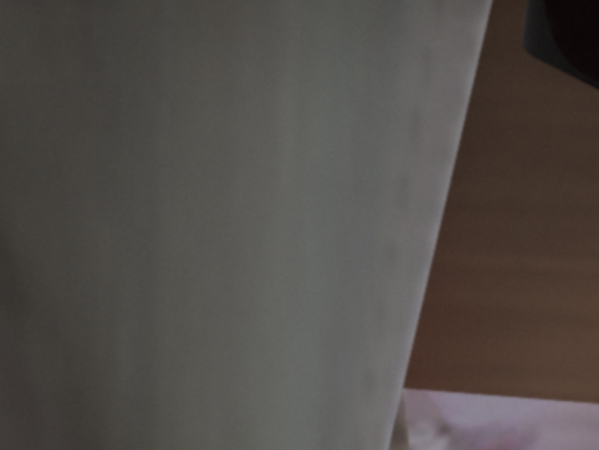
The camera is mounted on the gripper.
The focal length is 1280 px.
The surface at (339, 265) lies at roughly 6.7 in from the camera.
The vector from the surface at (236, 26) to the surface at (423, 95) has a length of 1.1 in.
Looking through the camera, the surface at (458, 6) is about 5.8 in away.
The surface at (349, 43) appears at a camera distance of 5.6 in.
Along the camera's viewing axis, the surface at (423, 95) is 6.1 in out.
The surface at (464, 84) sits 6.4 in from the camera.
